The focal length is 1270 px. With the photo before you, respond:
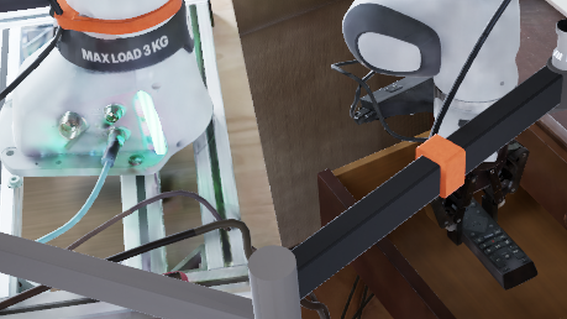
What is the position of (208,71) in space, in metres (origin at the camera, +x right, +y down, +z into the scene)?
(-0.084, -0.098, 1.408)

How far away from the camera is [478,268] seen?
1574 millimetres

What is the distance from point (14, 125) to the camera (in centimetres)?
128.8

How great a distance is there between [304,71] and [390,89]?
566 mm

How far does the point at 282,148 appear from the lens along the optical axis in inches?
79.72

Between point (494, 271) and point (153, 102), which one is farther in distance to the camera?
point (494, 271)

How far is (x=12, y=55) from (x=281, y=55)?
0.552m

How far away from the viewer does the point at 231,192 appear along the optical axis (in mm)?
1259

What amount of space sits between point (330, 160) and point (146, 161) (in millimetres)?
863

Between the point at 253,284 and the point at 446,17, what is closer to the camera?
the point at 253,284

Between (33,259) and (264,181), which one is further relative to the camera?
(264,181)

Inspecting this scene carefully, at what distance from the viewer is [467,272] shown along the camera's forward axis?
157.1cm

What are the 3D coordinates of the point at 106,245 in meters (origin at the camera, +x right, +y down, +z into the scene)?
(-0.177, 0.086, 1.267)

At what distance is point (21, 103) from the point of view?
1.256 meters

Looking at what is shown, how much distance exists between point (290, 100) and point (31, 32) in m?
0.572

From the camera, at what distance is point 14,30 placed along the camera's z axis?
1.491 m

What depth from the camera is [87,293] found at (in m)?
0.752
